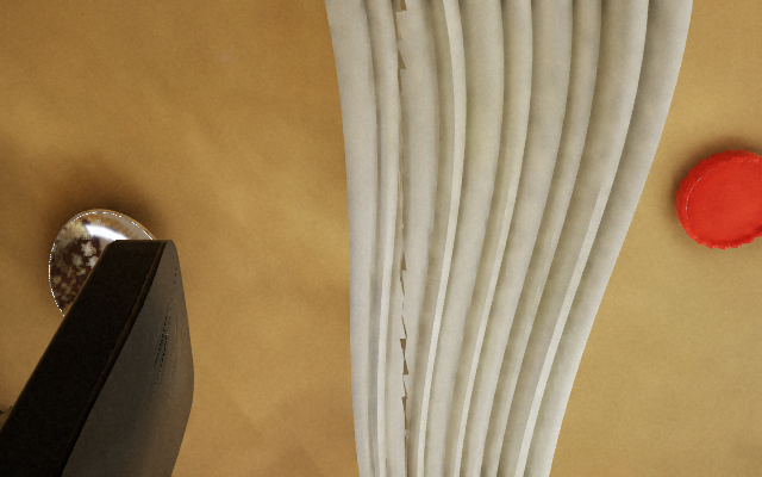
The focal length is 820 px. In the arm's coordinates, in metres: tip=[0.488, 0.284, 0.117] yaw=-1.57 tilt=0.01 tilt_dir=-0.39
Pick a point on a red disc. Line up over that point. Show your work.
Red disc: pixel (706, 197)
Spot straight below the gripper: (419, 5)
Offset right in the image ≈ 0.089 m
Offset up in the image ≈ -0.057 m
Image right, in the arm's axes = (cos(yaw), sin(yaw)) = (cos(-1.57), sin(-1.57)) = (0.001, -1.000)
Image up, in the arm's axes = (-sin(yaw), cos(yaw)) = (1.000, 0.001)
Move = offset right × image right + offset up × image up = 0.089 × (0.001, -1.000) + (-0.057) × (1.000, 0.001) = (-0.057, -0.089) m
Target = tip + move = (0.488, 0.284) + (-0.057, -0.089) = (0.431, 0.195) m
Length of the move = √((-0.057)² + (-0.089)²) = 0.106 m
Already lined up (within 0.02 m)? 0.106 ≥ 0.02, so no
